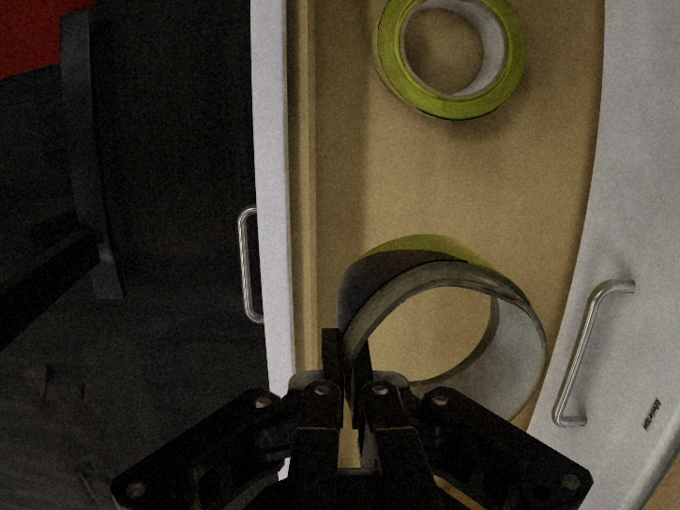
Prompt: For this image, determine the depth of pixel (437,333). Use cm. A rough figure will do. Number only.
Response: 44

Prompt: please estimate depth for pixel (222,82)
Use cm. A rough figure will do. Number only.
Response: 88

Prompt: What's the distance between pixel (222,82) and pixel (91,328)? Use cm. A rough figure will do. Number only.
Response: 77

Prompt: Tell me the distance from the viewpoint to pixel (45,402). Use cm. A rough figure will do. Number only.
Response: 121

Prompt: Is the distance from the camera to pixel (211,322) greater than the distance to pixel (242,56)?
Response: yes

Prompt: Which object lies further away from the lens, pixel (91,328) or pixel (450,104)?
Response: pixel (91,328)

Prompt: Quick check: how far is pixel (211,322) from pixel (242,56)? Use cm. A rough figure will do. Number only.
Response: 65

